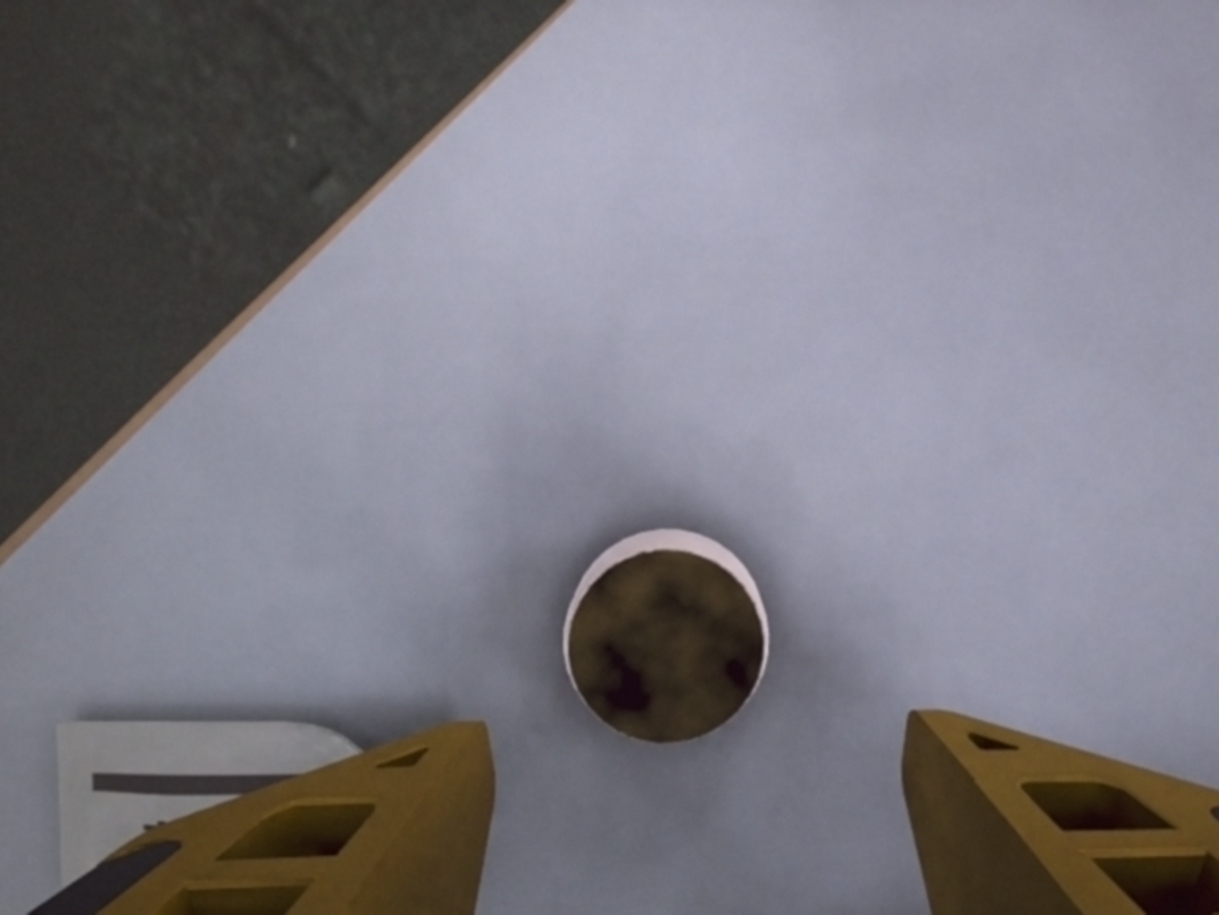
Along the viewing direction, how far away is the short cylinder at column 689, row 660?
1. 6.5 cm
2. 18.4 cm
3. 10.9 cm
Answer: 3.
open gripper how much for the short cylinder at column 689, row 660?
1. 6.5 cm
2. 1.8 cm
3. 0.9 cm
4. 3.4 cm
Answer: 4.
